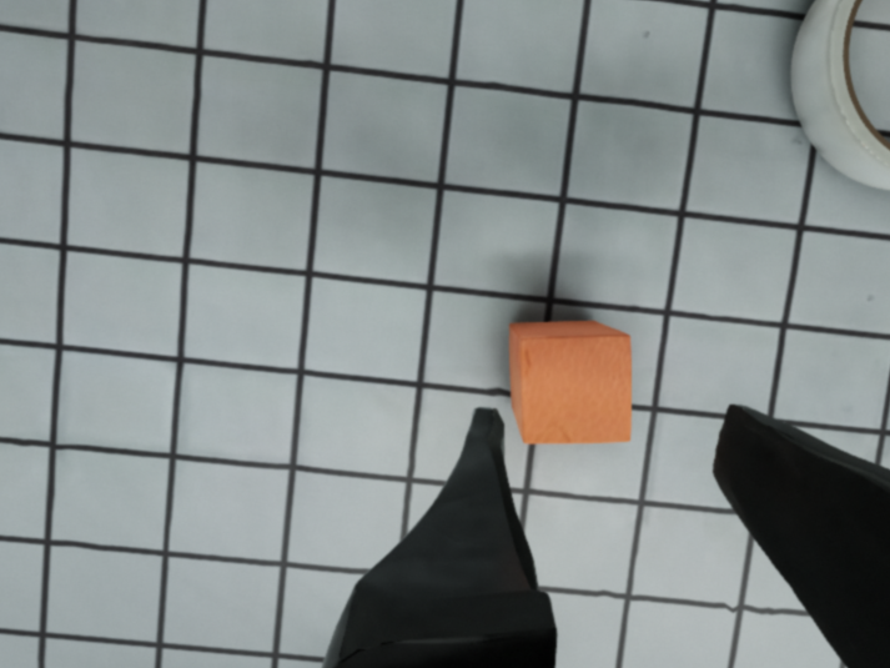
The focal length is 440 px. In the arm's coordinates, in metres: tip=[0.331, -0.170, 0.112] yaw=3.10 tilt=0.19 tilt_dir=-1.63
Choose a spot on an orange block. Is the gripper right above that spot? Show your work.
Orange block: pixel (562, 403)
Where the gripper would land: (583, 401)
Error right in the image ≈ -0.007 m
Error up in the image ≈ 0.000 m
Image right, in the arm's axes = (cos(yaw), sin(yaw)) = (cos(3.10), sin(3.10)) = (-0.999, 0.042)
Image up, in the arm's axes = (-sin(yaw), cos(yaw)) = (-0.042, -0.999)
Move = error right * image right + error up * image up = -0.007 * (-0.999, 0.042) + 0.000 * (-0.042, -0.999) = (0.007, 0.000) m
Target = tip + move = (0.331, -0.170) + (0.007, 0.000) = (0.338, -0.170) m
Distance to move = sqrt(0.007^2 + 0.000^2) = 0.007 m
Lined up (within 0.02 m)? 0.007 < 0.02, so yes
